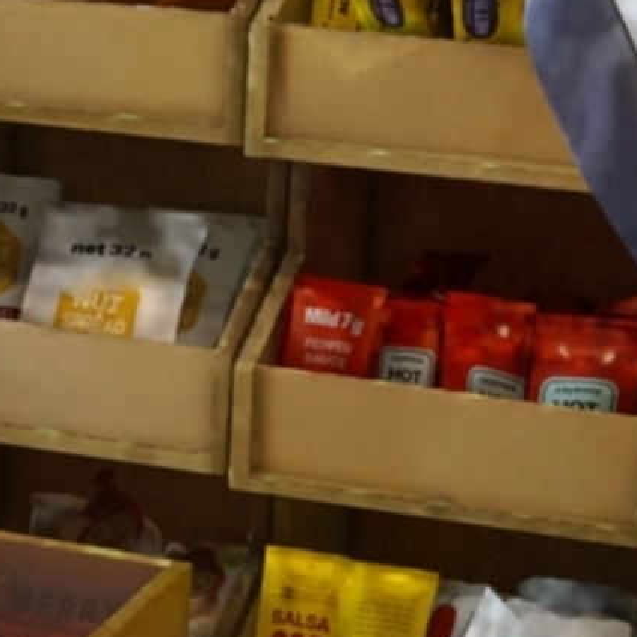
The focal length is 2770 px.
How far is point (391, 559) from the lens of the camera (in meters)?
1.209

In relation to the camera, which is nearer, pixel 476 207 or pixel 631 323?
pixel 631 323

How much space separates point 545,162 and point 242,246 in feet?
0.664

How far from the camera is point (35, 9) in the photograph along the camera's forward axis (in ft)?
3.461

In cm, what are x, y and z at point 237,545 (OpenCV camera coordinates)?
(-3.5, 10.0, 121.3)

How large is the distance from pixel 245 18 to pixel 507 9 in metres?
0.105

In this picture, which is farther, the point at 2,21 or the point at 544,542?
the point at 544,542

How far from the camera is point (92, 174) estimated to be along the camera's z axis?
122.2cm

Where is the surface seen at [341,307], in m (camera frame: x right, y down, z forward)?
(0.009, -0.004, 1.056)

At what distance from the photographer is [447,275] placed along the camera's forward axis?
1.073m

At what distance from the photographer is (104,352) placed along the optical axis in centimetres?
107.9

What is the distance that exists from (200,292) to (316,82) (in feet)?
0.516

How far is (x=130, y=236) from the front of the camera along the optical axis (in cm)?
114.3

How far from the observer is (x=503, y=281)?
1167 mm

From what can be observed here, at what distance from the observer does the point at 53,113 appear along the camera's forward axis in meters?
1.058

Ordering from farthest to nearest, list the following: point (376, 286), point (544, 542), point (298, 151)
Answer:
point (544, 542) > point (376, 286) > point (298, 151)

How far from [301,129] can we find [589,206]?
0.176 meters
